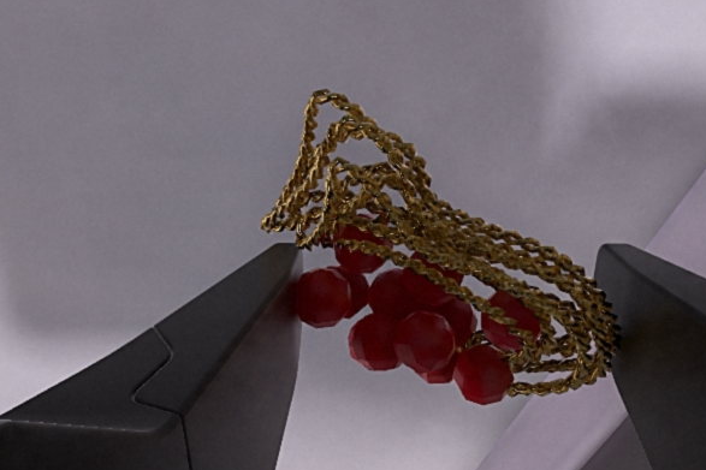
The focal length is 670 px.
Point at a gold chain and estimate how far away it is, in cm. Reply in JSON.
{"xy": [401, 303], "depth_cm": 9.8}
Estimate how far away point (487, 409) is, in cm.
16.7
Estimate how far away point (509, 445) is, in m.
0.167
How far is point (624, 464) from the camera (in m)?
0.135
